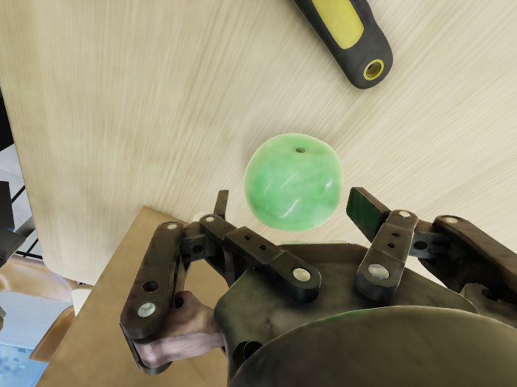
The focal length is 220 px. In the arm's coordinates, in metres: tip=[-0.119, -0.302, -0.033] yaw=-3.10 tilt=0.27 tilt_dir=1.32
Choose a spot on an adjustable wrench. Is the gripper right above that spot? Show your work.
Adjustable wrench: at (359, 47)
Going straight down, the gripper lands at: (281, 158)
Gap right in the image ~ 0.038 m
Gap up in the image ~ 0.086 m
Image right, in the arm's axes = (cos(yaw), sin(yaw)) = (cos(-3.10), sin(-3.10)) = (-0.999, -0.042)
Image up, in the arm's axes = (-sin(yaw), cos(yaw)) = (0.042, -0.999)
Move = gap right * image right + gap up * image up = 0.038 * (-0.999, -0.042) + 0.086 * (0.042, -0.999) = (-0.034, -0.088) m
New position = tip + move = (-0.119, -0.302) + (-0.034, -0.088) = (-0.153, -0.390) m
Length of the move = sqrt((-0.034)**2 + (-0.088)**2) = 0.094 m
Lined up (within 0.02 m)? 0.094 >= 0.02, so no
